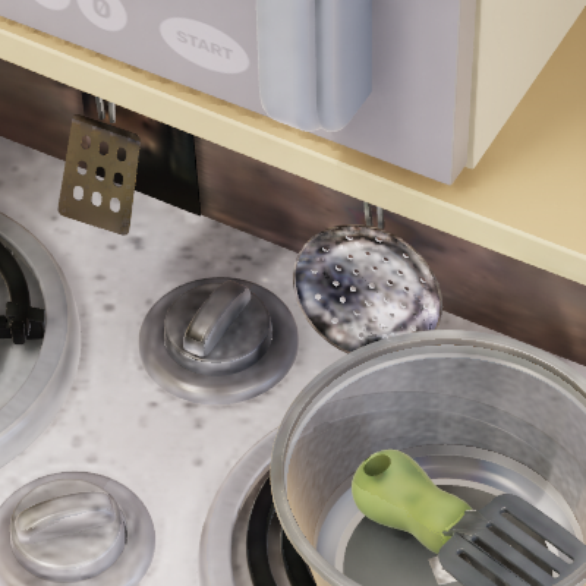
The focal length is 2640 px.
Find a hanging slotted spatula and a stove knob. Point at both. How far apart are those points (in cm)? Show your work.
Hanging slotted spatula: at (69, 205), depth ≈ 87.1 cm
Stove knob: at (56, 539), depth ≈ 84.4 cm
Offset in the image plane ≈ 10.8 cm
Depth offset = 87.1 − 84.4 = 2.7 cm
Total distance = √(offset in the image plane² + depth offset²) = √(10.8² + 2.7²) = 11.1 cm
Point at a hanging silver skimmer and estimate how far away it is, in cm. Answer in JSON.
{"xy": [327, 262], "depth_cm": 82.5}
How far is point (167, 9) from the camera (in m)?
0.63
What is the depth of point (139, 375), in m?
0.90
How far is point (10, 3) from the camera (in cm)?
66.1
